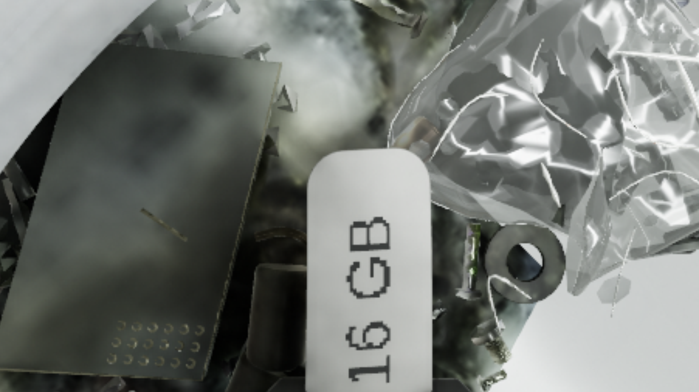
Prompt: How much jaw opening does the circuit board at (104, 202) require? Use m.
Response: approx. 0.032 metres

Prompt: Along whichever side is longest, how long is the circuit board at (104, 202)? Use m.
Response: approx. 0.052 metres

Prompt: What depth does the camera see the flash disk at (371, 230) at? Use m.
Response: approx. 0.070 metres

